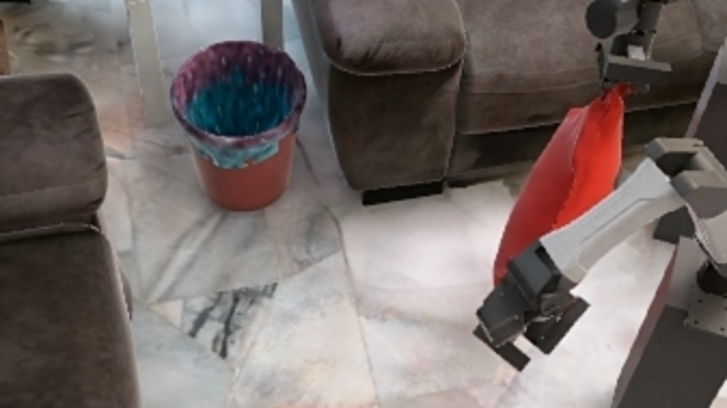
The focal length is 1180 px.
Based on this photo, what's the distance between the spot at (341, 245) and the spot at (210, 305)? In cm, please.
32
Estimate how far from the lens the bin at (247, 195) is. In cm, please.
255
Let me know the depth of the spot at (272, 80). In cm, please.
255
From where this photo was taken, how far away is the spot at (303, 210)? In cm, please.
262
the spot at (91, 33) further from lens than the spot at (471, 42)
(yes/no)
Yes.
